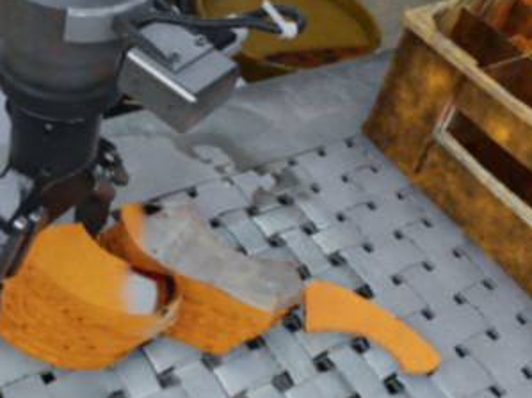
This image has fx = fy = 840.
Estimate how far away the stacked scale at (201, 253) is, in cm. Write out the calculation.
Actual size: about 11.9 cm
Edges: (131, 204), (279, 301)
Size in pixels = sqrt((279 - 131)^2 + (301 - 204)^2) = 177 px
Distance = focal length * actual size / size in pixels = 840 * 11.9 / 177 = 56.5 cm
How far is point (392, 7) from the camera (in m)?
1.727
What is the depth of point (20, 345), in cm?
52.1
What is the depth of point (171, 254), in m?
0.550
